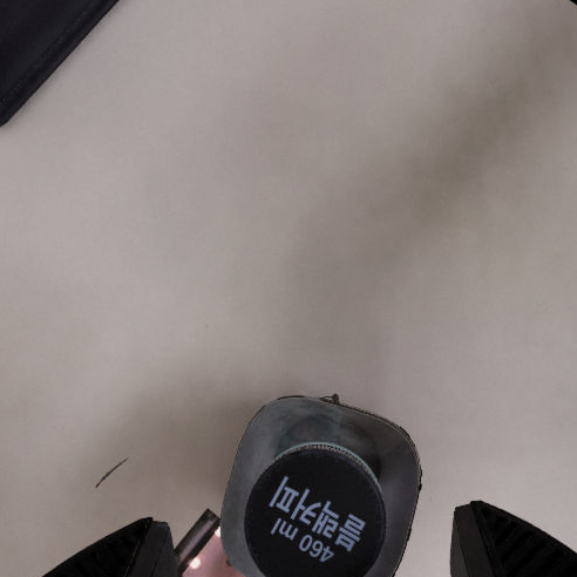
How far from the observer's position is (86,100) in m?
0.365

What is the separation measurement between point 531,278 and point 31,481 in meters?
0.311

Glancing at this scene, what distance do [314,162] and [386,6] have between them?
114 millimetres

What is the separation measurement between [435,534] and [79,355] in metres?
0.228

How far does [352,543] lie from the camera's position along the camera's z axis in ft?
0.441

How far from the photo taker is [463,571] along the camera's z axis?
0.377ft

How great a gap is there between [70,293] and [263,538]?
240mm

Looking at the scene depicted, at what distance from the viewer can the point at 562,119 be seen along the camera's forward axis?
334mm

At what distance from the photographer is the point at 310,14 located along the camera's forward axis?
0.366m

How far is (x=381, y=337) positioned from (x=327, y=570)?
18.9cm

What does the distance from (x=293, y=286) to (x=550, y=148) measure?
178 mm

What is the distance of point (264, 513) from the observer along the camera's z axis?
0.138 m

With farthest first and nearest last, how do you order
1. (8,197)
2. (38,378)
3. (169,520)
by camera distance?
(8,197) → (38,378) → (169,520)

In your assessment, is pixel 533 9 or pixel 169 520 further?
pixel 533 9

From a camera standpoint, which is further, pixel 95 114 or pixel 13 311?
pixel 95 114

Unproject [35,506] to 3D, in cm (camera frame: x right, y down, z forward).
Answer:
(-14.1, 12.3, 30.6)

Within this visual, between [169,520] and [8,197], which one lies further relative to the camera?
[8,197]

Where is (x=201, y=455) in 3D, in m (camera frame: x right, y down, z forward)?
(-0.049, 0.095, 0.304)

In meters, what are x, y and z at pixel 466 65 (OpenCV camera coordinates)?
(0.112, -0.138, 0.348)

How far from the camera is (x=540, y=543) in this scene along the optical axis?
117 mm

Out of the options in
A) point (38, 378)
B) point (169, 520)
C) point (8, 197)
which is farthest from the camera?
point (8, 197)

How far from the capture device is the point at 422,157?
0.336 metres

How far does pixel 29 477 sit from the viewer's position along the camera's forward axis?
0.310 metres
